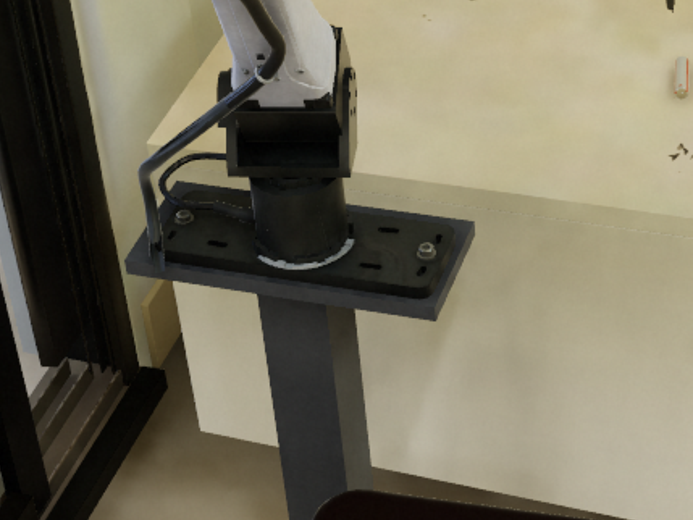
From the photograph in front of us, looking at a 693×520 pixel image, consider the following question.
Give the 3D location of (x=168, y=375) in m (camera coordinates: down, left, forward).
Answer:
(0.113, 0.173, 2.013)

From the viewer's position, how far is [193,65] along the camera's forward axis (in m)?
2.012

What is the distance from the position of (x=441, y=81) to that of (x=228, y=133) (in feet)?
0.923

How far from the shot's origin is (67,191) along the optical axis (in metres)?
1.833

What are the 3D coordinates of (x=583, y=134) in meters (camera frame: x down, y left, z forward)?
(-0.091, -0.173, 1.511)

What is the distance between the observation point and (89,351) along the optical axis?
196.7 cm

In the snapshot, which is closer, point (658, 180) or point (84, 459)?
point (658, 180)

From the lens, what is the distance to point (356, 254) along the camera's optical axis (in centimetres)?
138.7

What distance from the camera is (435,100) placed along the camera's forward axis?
5.125 feet

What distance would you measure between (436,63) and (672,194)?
0.246 m

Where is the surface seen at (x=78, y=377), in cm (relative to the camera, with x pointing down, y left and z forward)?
(11.3, 25.9, 198.9)

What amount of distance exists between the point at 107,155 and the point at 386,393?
0.388 metres

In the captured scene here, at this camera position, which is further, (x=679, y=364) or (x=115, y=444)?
(x=115, y=444)

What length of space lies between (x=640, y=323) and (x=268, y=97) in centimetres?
35.8

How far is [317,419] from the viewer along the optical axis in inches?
58.56

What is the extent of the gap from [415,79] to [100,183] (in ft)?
1.262

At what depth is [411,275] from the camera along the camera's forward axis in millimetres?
1365

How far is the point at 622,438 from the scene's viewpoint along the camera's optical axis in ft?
5.180

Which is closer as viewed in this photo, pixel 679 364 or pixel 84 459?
pixel 679 364

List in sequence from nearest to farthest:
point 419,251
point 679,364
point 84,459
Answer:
point 419,251 → point 679,364 → point 84,459

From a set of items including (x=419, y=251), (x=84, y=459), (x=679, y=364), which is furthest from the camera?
(x=84, y=459)

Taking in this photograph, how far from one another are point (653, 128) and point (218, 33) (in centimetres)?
60.7

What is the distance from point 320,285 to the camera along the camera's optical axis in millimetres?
1381
